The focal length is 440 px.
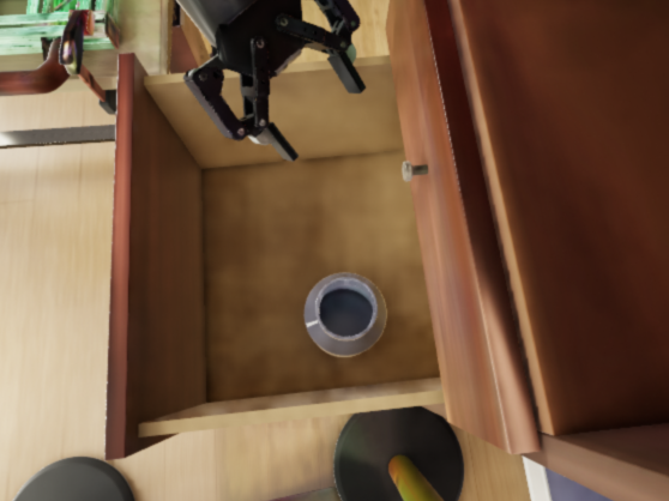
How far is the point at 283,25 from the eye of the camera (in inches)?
13.09

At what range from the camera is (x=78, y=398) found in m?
1.268

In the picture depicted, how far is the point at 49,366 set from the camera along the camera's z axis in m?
1.290

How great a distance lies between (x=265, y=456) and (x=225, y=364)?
2.622 feet

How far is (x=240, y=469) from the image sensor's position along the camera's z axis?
122.2 centimetres

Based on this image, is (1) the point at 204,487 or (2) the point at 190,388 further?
(1) the point at 204,487

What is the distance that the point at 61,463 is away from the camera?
1.202m

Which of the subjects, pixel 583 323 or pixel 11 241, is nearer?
pixel 583 323

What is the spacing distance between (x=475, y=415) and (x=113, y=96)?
0.717 metres

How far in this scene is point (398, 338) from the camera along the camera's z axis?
561 millimetres

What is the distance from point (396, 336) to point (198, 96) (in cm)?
36.8

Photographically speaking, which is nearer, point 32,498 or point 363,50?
point 32,498

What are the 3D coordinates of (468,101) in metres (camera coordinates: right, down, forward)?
(0.080, -0.089, 0.261)

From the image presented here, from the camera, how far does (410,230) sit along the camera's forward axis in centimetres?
59.6

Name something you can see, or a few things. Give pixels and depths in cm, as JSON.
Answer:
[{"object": "jar", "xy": [349, 325], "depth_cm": 56.0}]

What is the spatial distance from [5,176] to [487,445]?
1692mm

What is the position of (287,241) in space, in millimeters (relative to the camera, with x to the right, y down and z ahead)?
(-63, -12, 593)

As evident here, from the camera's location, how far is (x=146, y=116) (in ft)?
1.420
